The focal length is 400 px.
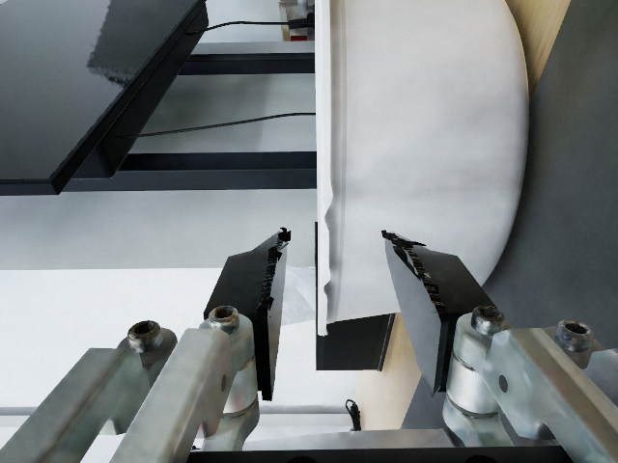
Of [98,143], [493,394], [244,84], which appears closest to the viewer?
[493,394]

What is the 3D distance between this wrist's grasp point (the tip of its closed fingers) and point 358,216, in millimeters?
34

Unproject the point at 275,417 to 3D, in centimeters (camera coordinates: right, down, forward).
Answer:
(-8.4, 46.6, 100.6)

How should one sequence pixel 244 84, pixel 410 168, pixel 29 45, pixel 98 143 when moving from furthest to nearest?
1. pixel 244 84
2. pixel 29 45
3. pixel 98 143
4. pixel 410 168

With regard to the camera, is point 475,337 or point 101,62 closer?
point 475,337

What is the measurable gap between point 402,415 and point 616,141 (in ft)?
1.32

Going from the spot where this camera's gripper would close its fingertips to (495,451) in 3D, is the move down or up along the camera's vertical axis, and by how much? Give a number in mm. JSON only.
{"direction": "down", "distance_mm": 24}

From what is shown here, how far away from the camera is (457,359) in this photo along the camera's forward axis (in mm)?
74

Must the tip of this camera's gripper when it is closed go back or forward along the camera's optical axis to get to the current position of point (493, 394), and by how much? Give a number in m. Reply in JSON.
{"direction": "back", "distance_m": 0.074}

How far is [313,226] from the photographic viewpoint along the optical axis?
74.4 centimetres

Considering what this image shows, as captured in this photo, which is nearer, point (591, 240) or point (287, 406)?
point (591, 240)

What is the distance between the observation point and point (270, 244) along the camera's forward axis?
11.5 centimetres

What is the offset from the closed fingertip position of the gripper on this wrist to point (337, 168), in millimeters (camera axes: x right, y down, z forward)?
(2, -27, 21)

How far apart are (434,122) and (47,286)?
761 mm

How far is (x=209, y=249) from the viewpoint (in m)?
0.70

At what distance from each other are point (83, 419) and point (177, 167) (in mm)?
688

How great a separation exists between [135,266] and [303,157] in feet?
1.12

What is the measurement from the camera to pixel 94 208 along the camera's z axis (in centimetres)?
79.4

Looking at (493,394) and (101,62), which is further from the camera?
(101,62)

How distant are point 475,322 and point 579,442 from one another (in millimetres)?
27

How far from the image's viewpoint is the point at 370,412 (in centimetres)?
71.3

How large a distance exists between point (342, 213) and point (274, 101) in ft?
3.38

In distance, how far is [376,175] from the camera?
0.16 meters

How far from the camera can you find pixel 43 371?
36.04 inches

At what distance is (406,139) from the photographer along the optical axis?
160 mm

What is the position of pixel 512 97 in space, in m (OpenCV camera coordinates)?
(0.084, -0.055, 0.166)

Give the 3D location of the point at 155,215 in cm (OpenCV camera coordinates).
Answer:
(-29.6, -3.1, 77.5)
